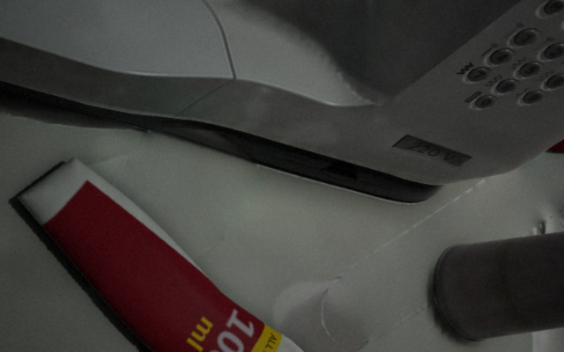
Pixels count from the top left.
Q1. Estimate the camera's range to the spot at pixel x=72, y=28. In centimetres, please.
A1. I'd say 26.2 cm.

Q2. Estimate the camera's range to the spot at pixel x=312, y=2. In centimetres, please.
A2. I'd say 33.2 cm.

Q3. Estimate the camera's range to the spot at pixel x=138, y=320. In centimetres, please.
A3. I'd say 30.3 cm.

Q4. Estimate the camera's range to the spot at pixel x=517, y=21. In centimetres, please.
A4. I'd say 25.9 cm.

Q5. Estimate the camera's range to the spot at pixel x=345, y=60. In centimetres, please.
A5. I'd say 32.7 cm.

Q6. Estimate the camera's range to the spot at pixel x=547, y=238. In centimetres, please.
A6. I'd say 36.1 cm.

